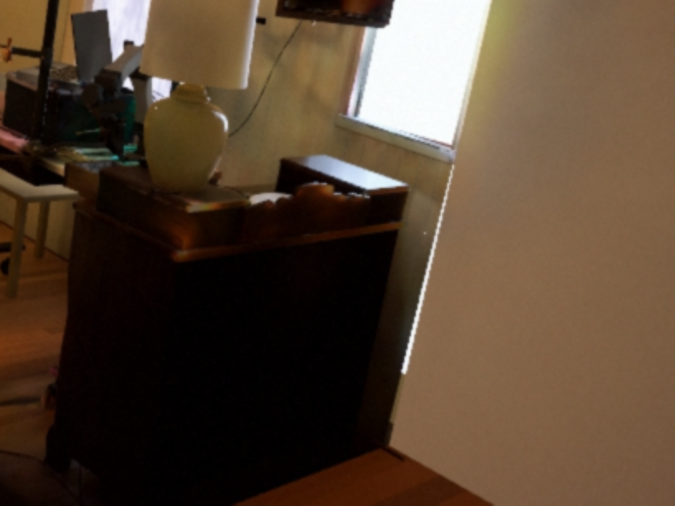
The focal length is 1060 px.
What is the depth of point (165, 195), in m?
2.82
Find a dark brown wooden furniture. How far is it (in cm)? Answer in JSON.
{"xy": [221, 218], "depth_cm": 286.4}
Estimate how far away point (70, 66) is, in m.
4.01
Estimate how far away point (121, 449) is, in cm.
301.5
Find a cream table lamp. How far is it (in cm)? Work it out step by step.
Position in the image: (185, 167)
Opposite edges: (143, 137), (227, 137)
Apparent size = 227 - 143 = 84 px
Actual size ≈ 22.3 cm
Depth = focal length · actual size / apparent size = 1060 · 22.3 / 84 = 281.4 cm
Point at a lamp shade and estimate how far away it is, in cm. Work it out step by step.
Position in the image: (212, 42)
Opposite edges: (147, 21), (252, 38)
Apparent size = √((252 - 147)² + (38 - 21)²) = 106 px
Actual size ≈ 27.7 cm
Depth = focal length · actual size / apparent size = 1060 · 27.7 / 106 = 277.0 cm
